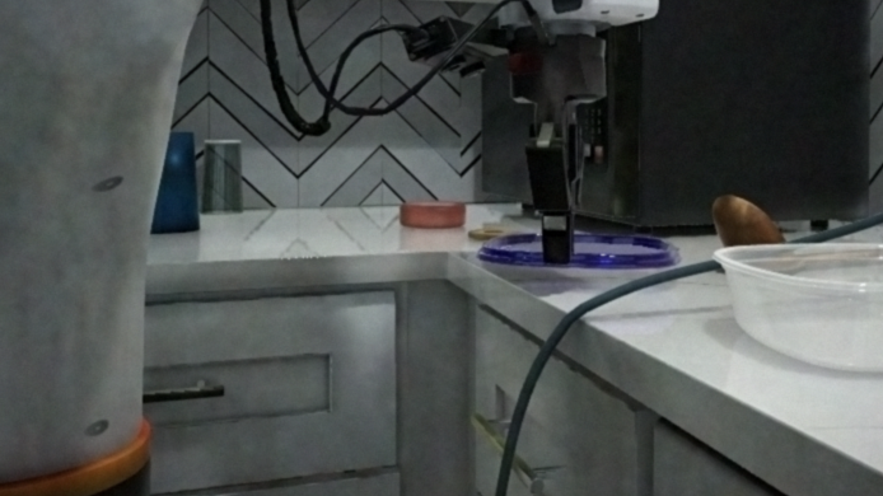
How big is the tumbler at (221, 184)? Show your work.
True size ≈ 11.8 cm
Opposite edges: (221, 140), (221, 214)
Size in pixels = 214 − 140 = 74 px
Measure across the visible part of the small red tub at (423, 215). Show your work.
True size ≈ 9.0 cm
Opposite edges: (399, 214), (465, 214)
Size in pixels = 465 − 399 = 66 px
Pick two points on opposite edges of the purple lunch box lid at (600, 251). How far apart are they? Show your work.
True size ≈ 16.4 cm
Opposite edges: (479, 249), (679, 253)
Size in pixels = √((679 − 479)² + (253 − 249)²) = 200 px
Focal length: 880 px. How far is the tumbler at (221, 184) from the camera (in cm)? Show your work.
Depth = focal length × true size / size in pixels = 880 × 11.8 / 74 = 140.3 cm
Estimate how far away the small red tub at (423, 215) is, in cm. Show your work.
Depth = focal length × true size / size in pixels = 880 × 9.0 / 66 = 120.0 cm
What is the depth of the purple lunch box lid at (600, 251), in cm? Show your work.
Depth = focal length × true size / size in pixels = 880 × 16.4 / 200 = 72.2 cm
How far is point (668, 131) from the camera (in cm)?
106.3
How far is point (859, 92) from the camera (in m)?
1.15
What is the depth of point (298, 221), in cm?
127.9
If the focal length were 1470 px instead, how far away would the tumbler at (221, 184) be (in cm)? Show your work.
Depth = focal length × true size / size in pixels = 1470 × 11.8 / 74 = 234.4 cm
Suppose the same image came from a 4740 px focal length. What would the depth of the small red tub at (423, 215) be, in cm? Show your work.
Depth = focal length × true size / size in pixels = 4740 × 9.0 / 66 = 646.4 cm
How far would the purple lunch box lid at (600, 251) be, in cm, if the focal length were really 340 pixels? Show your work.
Depth = focal length × true size / size in pixels = 340 × 16.4 / 200 = 27.9 cm
